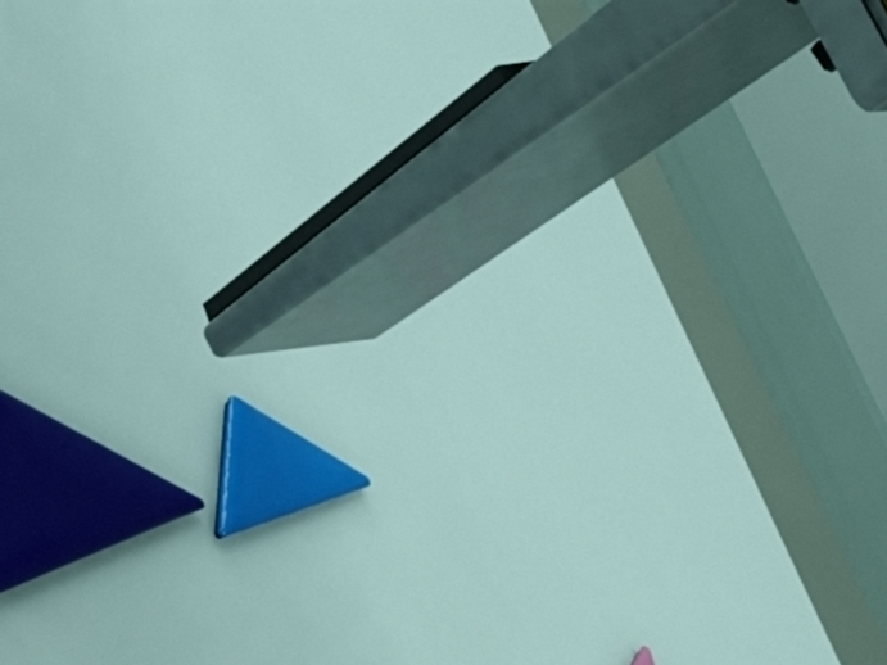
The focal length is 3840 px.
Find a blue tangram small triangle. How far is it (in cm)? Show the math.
Location: (272, 461)
Opposite edges: (257, 408), (294, 513)
Size in pixels = sqrt((294 - 257)^2 + (513 - 408)^2) = 111 px
Actual size ≈ 1.8 cm
Depth = focal length * actual size / size in pixels = 3840 * 1.8 / 111 = 62.3 cm
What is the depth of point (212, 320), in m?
0.44
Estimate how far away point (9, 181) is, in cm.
58.5
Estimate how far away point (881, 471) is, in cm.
217.4
